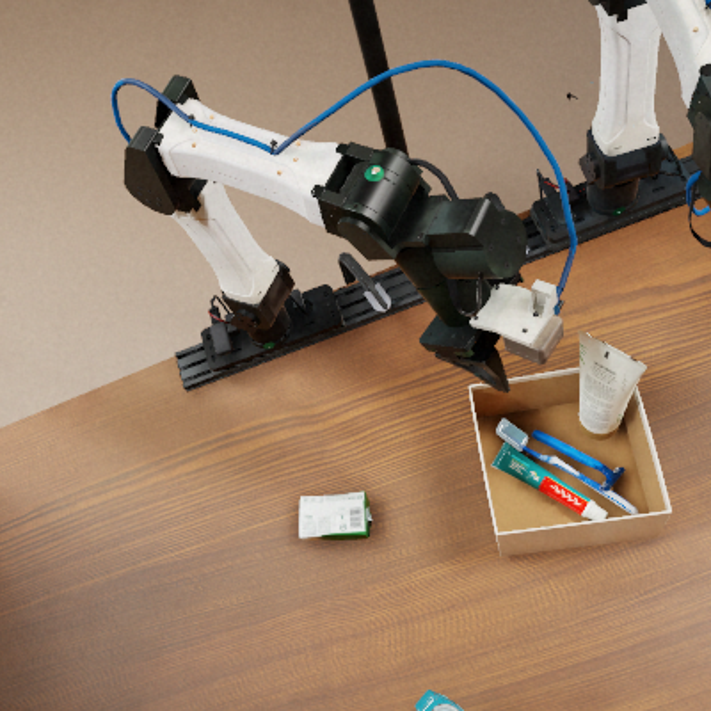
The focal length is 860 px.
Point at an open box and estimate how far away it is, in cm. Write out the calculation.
Location: (523, 527)
Endpoints: (557, 371), (585, 545)
Size in pixels = √((585 - 557)² + (545 - 371)²) = 176 px
Physical size ≈ 20.3 cm
Distance from the camera = focal length · physical size / size in pixels = 860 · 20.3 / 176 = 99.2 cm
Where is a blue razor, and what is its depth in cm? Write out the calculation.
Location: (608, 471)
Endpoints: (543, 431), (616, 481)
Size in pixels = √((616 - 543)² + (481 - 431)²) = 88 px
Physical size ≈ 10.2 cm
Distance from the camera = focal length · physical size / size in pixels = 860 · 10.2 / 88 = 99.7 cm
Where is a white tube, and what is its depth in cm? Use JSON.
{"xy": [608, 374], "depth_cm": 92.4}
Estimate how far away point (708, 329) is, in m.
1.089
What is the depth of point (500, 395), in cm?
105.9
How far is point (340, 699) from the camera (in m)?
1.014
